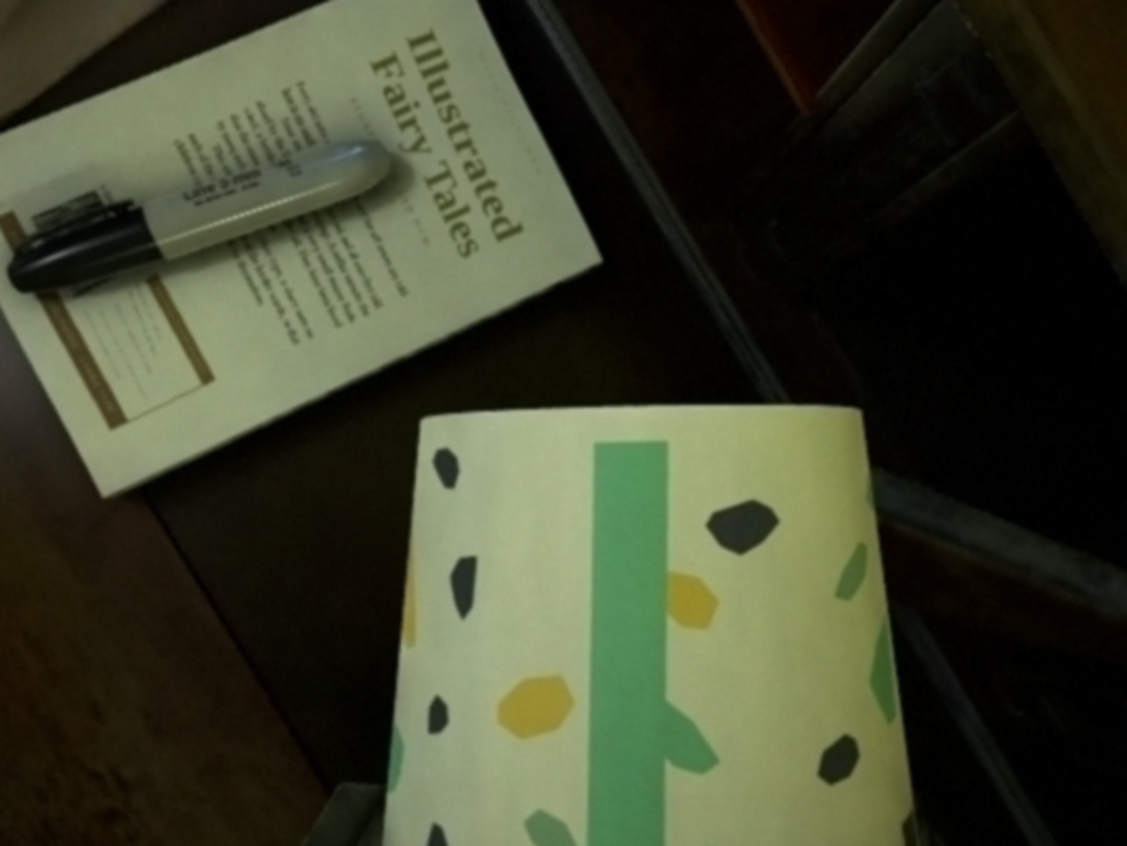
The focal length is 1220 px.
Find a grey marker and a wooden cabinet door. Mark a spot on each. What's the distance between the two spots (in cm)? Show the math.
Grey marker: pixel (215, 208), depth ≈ 42.0 cm
Wooden cabinet door: pixel (1033, 601), depth ≈ 30.7 cm
Difference across the image ≈ 27.5 cm
Depth difference = 42.0 - 30.7 = 11.3 cm
Distance = √(difference across the image² + depth difference²) = √(27.5² + 11.3²) = 29.7 cm
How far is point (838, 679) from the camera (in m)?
0.142
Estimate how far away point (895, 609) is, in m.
0.493
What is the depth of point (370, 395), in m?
0.466
